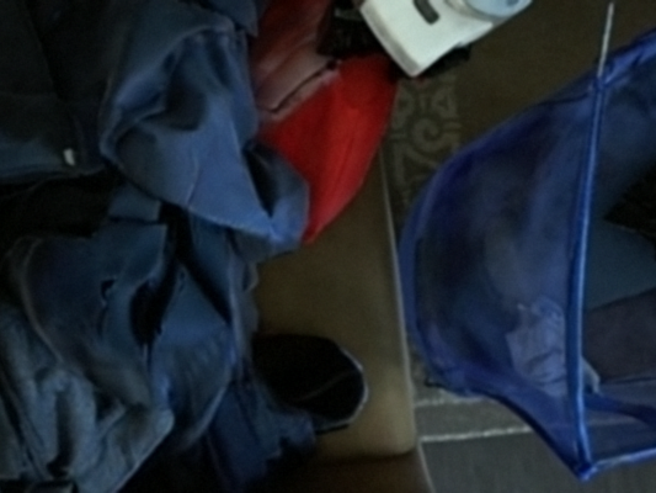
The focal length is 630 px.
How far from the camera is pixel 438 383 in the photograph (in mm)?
966

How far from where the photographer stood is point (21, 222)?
17.09 inches

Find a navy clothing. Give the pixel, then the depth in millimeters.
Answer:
(220, 445), 532 millimeters

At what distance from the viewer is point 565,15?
1.134 metres

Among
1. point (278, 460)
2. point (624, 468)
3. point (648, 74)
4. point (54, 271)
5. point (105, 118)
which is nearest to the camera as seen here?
point (54, 271)

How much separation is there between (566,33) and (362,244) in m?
0.707

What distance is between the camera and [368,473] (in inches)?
24.76

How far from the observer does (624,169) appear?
2.182ft

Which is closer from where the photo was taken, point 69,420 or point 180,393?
point 69,420

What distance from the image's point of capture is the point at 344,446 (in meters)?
0.675

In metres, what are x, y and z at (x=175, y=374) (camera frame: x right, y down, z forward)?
(-0.110, 0.092, 0.453)

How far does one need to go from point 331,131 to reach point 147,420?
312mm

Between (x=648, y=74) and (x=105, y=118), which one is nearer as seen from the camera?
(x=105, y=118)

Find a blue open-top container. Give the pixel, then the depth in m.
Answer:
(508,305), 0.547 m

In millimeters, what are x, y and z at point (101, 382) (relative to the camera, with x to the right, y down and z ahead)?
(-168, 101, 466)

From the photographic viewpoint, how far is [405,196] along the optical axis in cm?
113.2

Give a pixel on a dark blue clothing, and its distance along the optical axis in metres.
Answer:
(54, 249), 0.394 metres

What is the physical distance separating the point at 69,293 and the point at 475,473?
0.908 meters

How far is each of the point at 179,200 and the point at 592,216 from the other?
44.3 centimetres

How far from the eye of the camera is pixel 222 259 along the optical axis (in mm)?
455
